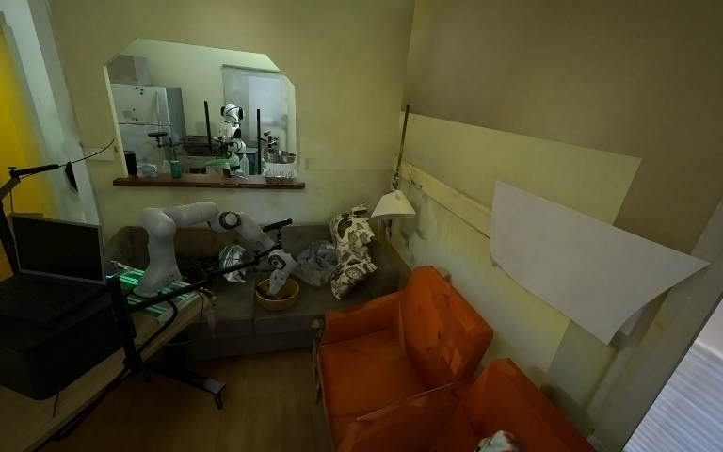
Which is farther from the spot the photo was taken from, pixel (192, 402) or the silver metal pot near (272, 155)? The silver metal pot near (272, 155).
Which is farther from the spot the photo was taken from, pixel (345, 91) or pixel (334, 403)? Pixel (345, 91).
what is distance of pixel (362, 155) to the camera Approx. 2.58 m.
